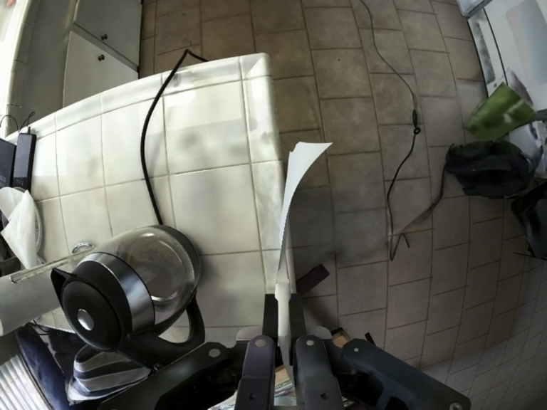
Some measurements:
The segment joining the kettle stand cable at column 158, row 95 and the white paper sheet at column 300, row 164 has a length of 14 inches.
Seen from the camera, the kettle stand cable at column 158, row 95 lies at a depth of 16 inches.
Measured point to point, the backpack at column 481, row 171 and the folded white paper towel at column 21, row 216 are 69 inches apart.
Relative to the camera, the glass electric kettle at column 127, row 321 sits at a depth of 10 inches.
The depth of the white paper sheet at column 300, row 164 is 7 inches.
Seen from the camera, the folded white paper towel at column 21, row 216 lies at a depth of 18 inches.
The camera sees the metal paper towel holder at column 81, row 252 at a depth of 17 inches.
Along the camera's viewing axis, point column 331, row 196 is 54 inches out.
